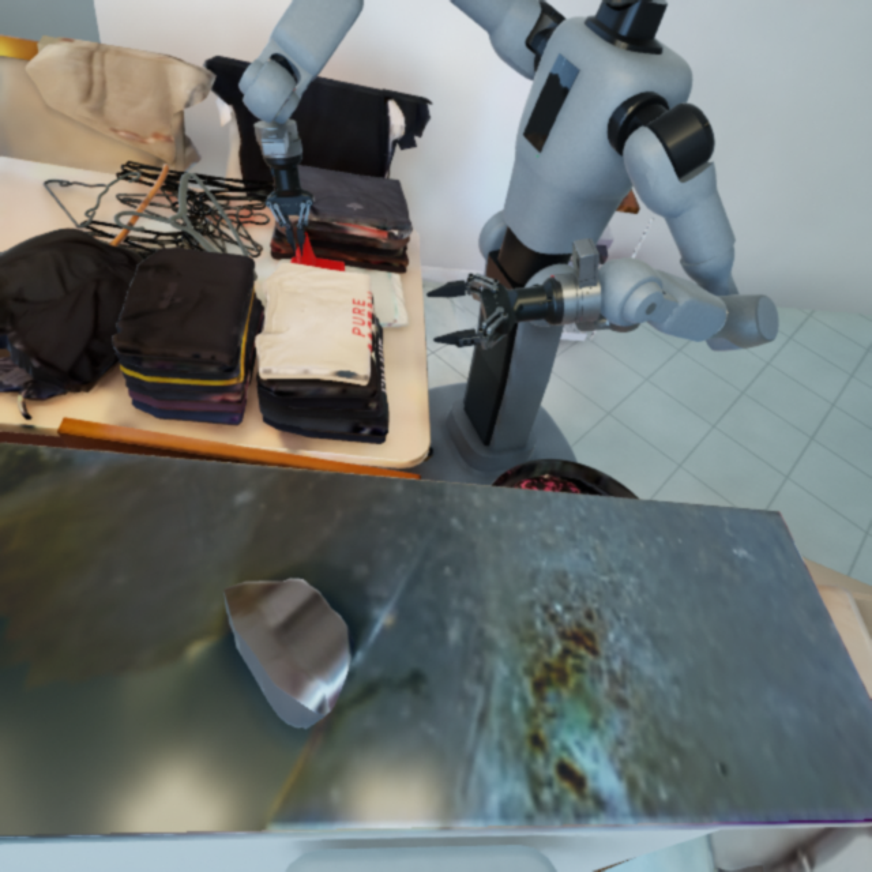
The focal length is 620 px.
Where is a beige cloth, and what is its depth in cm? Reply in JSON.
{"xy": [89, 83], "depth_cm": 145.6}
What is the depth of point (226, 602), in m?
0.56
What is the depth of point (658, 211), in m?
1.02
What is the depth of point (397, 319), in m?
1.34
